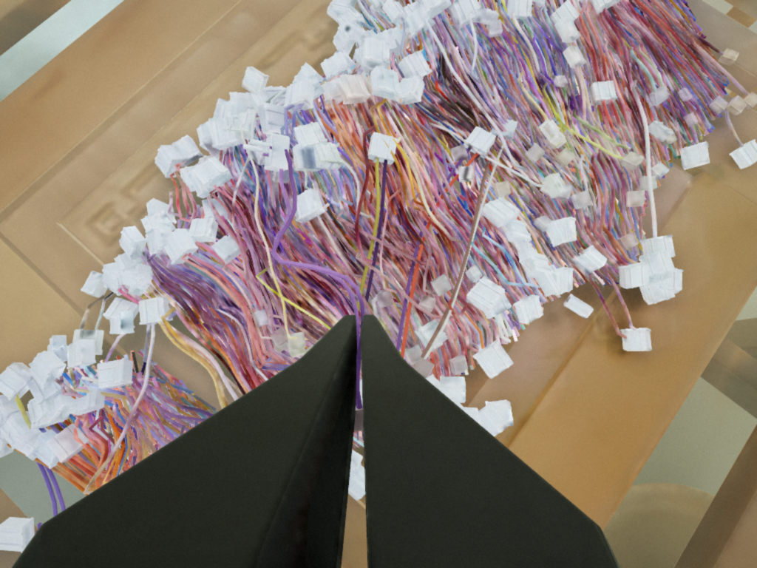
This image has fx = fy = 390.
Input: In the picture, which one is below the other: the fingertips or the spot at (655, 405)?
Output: In the picture, the spot at (655, 405) is below the fingertips.
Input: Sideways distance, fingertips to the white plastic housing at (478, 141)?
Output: I'd say 45 millimetres right.
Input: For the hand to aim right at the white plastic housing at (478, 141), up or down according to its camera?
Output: In the picture, up.
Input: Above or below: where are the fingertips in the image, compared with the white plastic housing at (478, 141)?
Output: The fingertips appear below the white plastic housing at (478, 141) in the image.
